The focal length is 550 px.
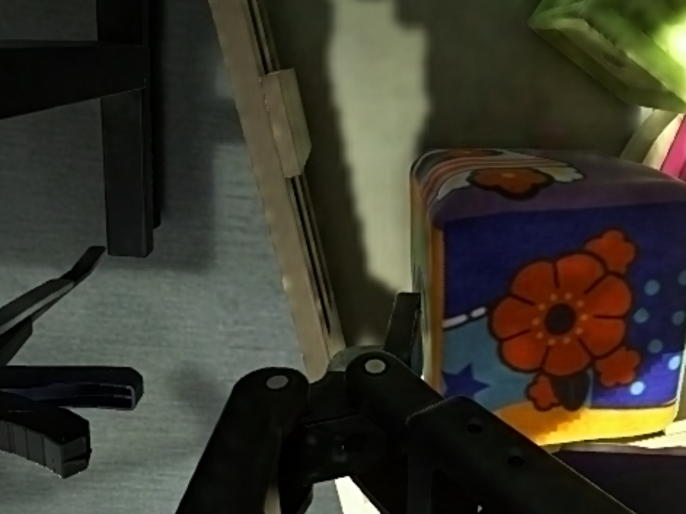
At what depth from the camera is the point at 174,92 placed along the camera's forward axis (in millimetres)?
912

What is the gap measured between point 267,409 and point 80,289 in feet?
3.42

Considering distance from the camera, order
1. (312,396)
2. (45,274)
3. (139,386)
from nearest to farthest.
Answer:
(312,396) → (139,386) → (45,274)

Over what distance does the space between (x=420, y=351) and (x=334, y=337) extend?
8.1cm

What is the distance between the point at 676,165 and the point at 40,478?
51.88 inches

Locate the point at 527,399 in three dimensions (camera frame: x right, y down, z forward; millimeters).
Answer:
(54, 41, 156)

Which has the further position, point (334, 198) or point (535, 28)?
point (334, 198)

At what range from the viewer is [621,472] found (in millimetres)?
83

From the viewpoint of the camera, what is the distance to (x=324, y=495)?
120.8 cm

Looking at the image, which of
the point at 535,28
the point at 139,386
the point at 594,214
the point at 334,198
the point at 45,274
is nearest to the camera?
the point at 594,214

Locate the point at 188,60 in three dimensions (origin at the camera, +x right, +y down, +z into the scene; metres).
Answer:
(-0.243, -0.315, 0.893)

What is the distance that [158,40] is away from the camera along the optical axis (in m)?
0.88

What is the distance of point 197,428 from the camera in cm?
115.0

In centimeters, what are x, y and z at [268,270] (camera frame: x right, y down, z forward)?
(-13.0, 2.1, 102.3)

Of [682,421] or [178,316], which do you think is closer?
[682,421]

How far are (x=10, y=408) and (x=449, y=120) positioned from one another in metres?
0.24

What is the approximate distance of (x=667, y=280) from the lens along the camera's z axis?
143 millimetres

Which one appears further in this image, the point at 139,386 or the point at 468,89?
the point at 139,386

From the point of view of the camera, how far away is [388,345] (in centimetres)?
12.5

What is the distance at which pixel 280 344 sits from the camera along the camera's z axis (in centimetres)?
107.8

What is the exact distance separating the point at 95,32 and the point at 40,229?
1.141 ft

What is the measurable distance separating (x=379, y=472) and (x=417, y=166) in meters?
0.11

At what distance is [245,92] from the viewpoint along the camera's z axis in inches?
6.14
